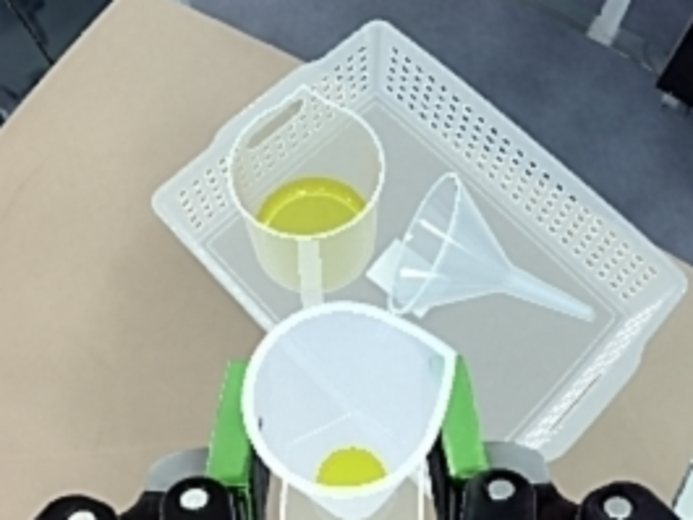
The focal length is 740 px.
Input: The graduated measuring cylinder located at (x=338, y=453) — depth? Tell me briefly.
Output: 30.9 cm from the camera.
Input: How far does the camera sit from the clear plastic funnel located at (x=458, y=254)? Answer in a sentence.
Output: The depth is 44.0 cm.
Input: Compare the depth of the clear beaker located at (x=296, y=150) and the spot at (x=150, y=45). Which is farther? Answer in a sentence.
Output: The spot at (x=150, y=45) is further.
